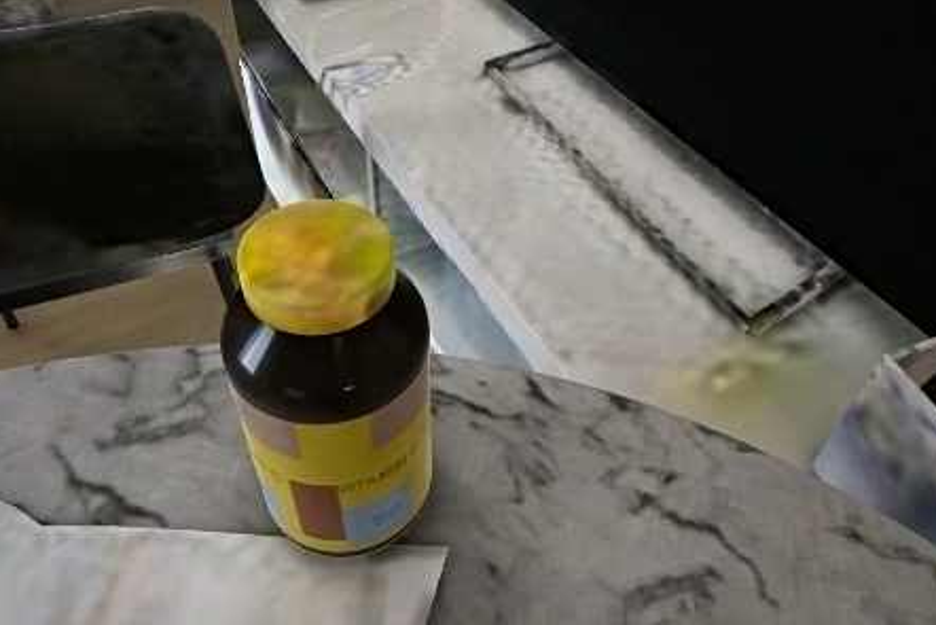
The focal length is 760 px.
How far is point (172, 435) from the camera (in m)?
0.39
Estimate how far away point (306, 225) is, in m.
0.28
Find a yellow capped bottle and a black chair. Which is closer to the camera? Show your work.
Yellow capped bottle: pixel (303, 445), depth ≈ 28.6 cm
Black chair: pixel (96, 204), depth ≈ 73.8 cm
Comparison: 28.6 < 73.8
Closer to the camera: yellow capped bottle
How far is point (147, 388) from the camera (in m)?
0.41
